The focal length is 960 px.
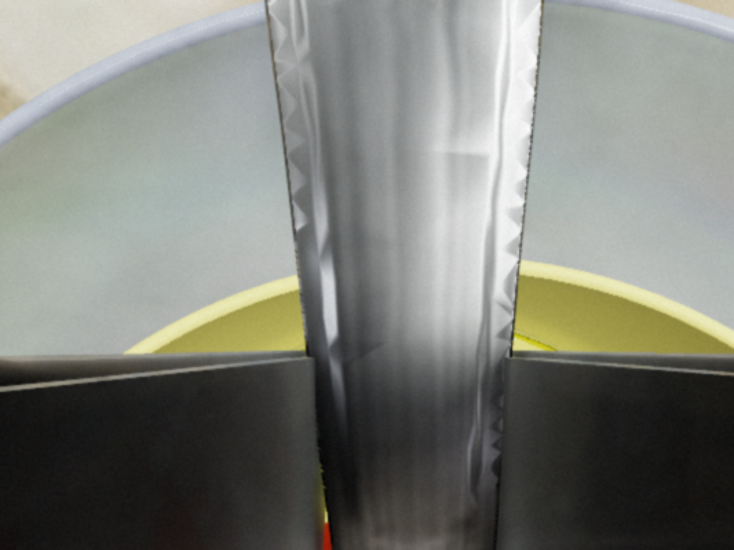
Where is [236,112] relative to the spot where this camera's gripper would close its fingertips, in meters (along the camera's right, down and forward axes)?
(-0.019, -0.030, 0.030)

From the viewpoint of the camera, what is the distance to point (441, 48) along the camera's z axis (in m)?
0.066

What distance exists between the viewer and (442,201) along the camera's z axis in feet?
0.222

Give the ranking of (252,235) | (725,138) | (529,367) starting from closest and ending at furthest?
(529,367) < (725,138) < (252,235)

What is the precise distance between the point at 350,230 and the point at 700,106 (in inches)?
2.36

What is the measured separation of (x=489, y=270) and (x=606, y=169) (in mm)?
63

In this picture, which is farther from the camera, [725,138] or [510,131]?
[725,138]

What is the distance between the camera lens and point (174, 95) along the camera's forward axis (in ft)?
0.357

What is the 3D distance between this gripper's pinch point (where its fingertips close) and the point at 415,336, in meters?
0.017

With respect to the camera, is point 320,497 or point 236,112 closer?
point 320,497

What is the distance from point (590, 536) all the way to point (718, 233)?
0.092 m

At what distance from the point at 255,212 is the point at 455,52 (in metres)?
0.070

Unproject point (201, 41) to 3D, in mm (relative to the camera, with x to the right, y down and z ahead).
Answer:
(-17, -25, 102)

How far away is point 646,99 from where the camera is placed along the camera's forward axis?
112 mm

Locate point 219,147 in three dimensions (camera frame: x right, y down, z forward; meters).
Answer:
(-0.018, -0.016, 0.120)

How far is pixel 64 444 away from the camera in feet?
0.072

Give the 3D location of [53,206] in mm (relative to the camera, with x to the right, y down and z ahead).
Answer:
(-38, -8, 116)

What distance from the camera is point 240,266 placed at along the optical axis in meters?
0.140

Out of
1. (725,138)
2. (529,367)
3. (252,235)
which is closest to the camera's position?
(529,367)

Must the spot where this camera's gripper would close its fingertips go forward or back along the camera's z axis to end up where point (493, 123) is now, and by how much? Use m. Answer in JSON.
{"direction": "back", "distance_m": 0.018}

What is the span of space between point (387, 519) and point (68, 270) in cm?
6.9

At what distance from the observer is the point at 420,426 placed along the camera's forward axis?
0.233 ft

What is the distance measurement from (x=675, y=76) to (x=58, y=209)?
0.074m

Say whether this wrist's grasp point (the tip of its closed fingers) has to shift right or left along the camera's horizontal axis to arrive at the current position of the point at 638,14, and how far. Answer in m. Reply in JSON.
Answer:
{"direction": "right", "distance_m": 0.025}

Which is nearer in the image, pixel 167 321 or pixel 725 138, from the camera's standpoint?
pixel 725 138

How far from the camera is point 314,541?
7.2 centimetres

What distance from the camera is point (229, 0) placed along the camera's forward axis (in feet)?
0.581
